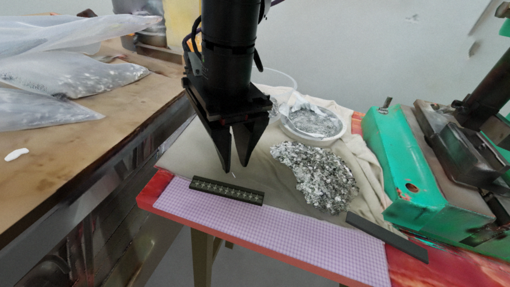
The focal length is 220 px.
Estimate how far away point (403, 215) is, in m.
0.276
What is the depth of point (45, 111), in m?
0.312
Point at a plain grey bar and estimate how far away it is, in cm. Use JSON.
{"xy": [360, 223], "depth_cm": 27.2}
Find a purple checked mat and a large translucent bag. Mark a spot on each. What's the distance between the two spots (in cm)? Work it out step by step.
Purple checked mat: pixel (180, 202), depth ≈ 26.4 cm
Large translucent bag: pixel (22, 35), depth ≈ 28.7 cm
Gap across the image ≈ 29.5 cm
Depth gap = 28.7 - 26.4 = 2.3 cm
Distance = √(gap across the image² + depth gap²) = √(29.5² + 2.3²) = 29.6 cm
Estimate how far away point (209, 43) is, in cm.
22.6
